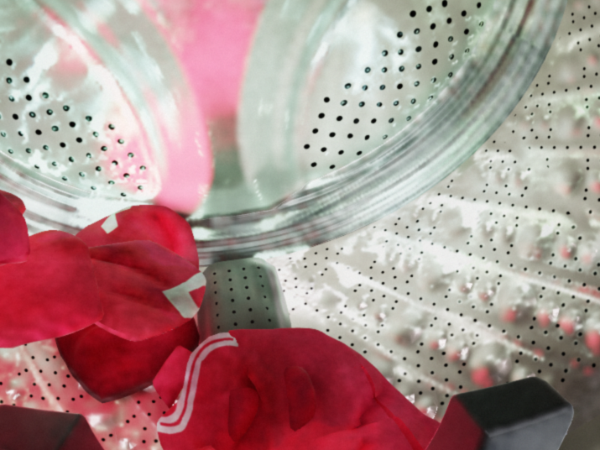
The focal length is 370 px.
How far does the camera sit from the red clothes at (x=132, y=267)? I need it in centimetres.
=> In this image, the depth of the red clothes at (x=132, y=267) is roughly 18.7 centimetres.
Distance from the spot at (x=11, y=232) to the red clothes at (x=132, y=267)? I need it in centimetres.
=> The distance from the red clothes at (x=132, y=267) to the spot at (x=11, y=232) is 10.9 centimetres.
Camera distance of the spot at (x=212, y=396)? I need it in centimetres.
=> The estimated depth of the spot at (x=212, y=396) from the camera is 17.6 centimetres.
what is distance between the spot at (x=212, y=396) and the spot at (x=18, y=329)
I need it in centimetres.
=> The straight-line distance between the spot at (x=212, y=396) and the spot at (x=18, y=329) is 11.5 centimetres.
